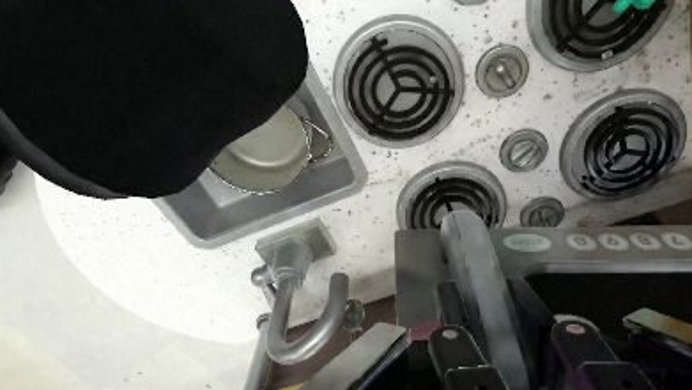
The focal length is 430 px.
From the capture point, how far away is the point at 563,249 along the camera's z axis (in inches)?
8.15

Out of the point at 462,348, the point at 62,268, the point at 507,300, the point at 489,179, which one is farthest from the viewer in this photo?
the point at 62,268

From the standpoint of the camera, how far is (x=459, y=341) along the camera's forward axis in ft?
0.36

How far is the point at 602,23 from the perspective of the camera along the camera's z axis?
38.8 centimetres

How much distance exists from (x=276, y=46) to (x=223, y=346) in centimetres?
166.8

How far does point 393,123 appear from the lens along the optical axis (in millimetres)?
448

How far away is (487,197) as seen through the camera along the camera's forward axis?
1.584 ft

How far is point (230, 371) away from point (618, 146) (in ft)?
5.10

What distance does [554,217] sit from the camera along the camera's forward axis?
0.50 m

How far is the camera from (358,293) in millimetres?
599

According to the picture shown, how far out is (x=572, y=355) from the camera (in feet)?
0.32

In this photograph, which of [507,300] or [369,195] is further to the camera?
[369,195]

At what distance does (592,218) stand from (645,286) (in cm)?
28.1

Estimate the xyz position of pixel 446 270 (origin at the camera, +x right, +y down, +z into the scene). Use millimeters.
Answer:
(49, 36, 201)

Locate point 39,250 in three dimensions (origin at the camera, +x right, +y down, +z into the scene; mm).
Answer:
(-904, 169, 1366)

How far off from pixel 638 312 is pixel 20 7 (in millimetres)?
134

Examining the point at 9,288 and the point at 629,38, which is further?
the point at 9,288
